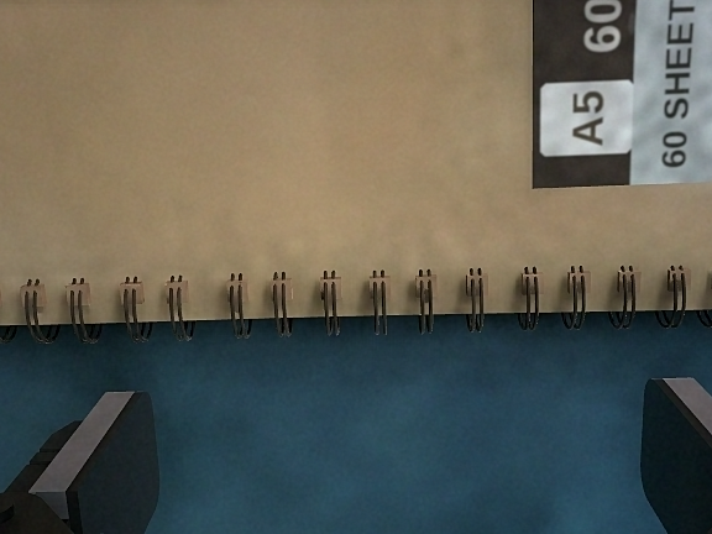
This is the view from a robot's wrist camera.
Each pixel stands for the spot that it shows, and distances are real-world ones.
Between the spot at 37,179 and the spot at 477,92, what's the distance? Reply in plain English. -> That's roughly 76 mm.
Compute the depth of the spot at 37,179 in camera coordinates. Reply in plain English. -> The spot at 37,179 sits about 144 mm away.
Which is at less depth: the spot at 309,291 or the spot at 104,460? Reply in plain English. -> Closer: the spot at 104,460
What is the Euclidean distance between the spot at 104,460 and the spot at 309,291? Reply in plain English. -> approx 45 mm
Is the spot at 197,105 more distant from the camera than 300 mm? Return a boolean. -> False
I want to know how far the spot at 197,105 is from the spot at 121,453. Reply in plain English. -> I'd say 57 mm.
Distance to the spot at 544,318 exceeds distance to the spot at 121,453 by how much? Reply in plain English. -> Close to 30 mm.
